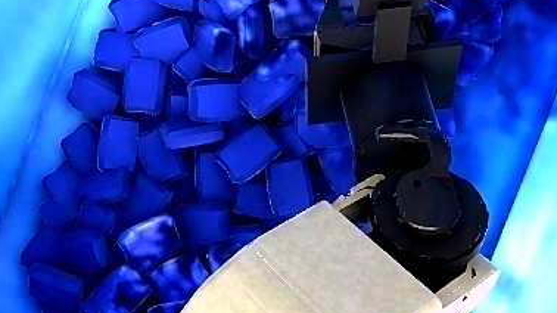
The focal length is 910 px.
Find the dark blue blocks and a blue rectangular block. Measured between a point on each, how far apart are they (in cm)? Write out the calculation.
Dark blue blocks: at (100, 288), depth ≈ 73.9 cm
Blue rectangular block: at (293, 172), depth ≈ 72.0 cm
Offset across the image ≈ 18.2 cm
Depth offset = 73.9 - 72.0 = 1.9 cm
Total distance = √(offset across the image² + depth offset²) = √(18.2² + 1.9²) = 18.3 cm
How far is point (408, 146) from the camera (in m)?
0.569
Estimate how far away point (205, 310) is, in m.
0.466
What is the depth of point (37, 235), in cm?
76.9
